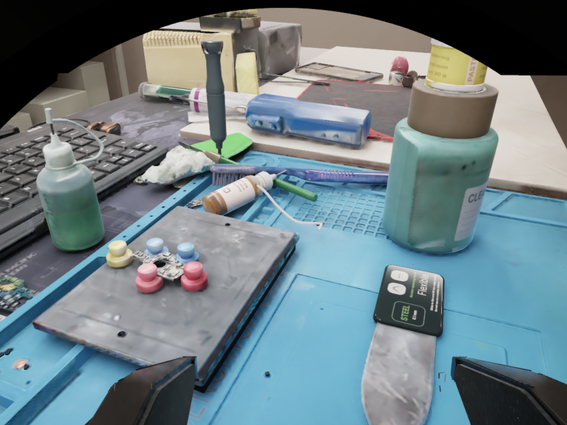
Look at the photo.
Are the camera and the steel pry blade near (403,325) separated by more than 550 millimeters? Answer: Nope
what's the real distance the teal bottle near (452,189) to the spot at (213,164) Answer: Approximately 185 millimeters
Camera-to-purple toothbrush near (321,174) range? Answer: Approximately 360 millimeters
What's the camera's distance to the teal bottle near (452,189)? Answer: Approximately 262 millimeters
